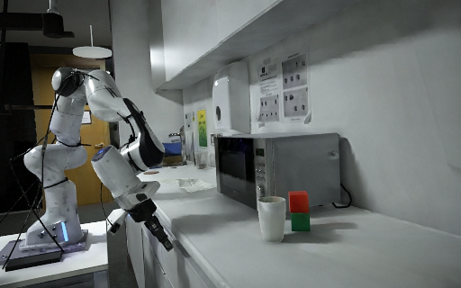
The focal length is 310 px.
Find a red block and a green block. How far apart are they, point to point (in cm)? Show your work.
Red block: at (297, 206), depth ~ 84.4 cm
Green block: at (297, 224), depth ~ 84.2 cm
Offset in the image plane ~ 4.8 cm
Depth offset = 84.4 - 84.2 = 0.2 cm
Distance = sqrt(offset in the image plane**2 + depth offset**2) = sqrt(4.8**2 + 0.2**2) = 4.8 cm
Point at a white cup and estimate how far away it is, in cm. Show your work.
Position in the image: (270, 207)
Edge pixels: (271, 196), (271, 242)
Apparent span = 242 - 196 = 46 px
Actual span ~ 11.8 cm
Depth = focal length * actual span / apparent span = 310 * 11.8 / 46 = 79.5 cm
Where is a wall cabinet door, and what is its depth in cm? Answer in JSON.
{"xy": [194, 14], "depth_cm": 155.4}
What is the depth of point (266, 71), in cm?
150.9
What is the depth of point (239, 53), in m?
1.590
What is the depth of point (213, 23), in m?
1.322
